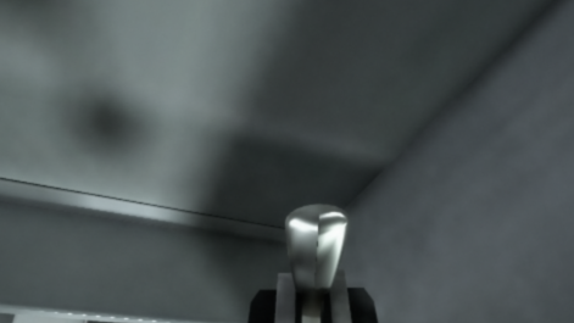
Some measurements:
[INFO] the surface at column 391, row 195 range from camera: 24.3 cm
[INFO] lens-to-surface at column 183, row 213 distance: 29.0 cm
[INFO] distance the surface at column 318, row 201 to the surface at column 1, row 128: 17.3 cm
